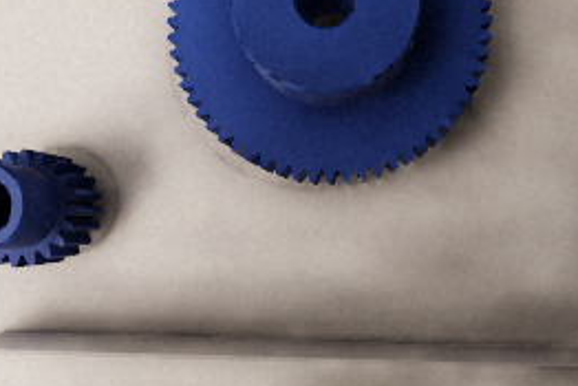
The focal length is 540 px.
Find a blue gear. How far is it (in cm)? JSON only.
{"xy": [23, 219], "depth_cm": 9.2}
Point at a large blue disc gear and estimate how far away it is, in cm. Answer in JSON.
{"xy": [323, 80], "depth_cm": 9.4}
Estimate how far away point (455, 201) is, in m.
0.11
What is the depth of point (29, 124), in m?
0.11
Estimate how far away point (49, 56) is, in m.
0.12
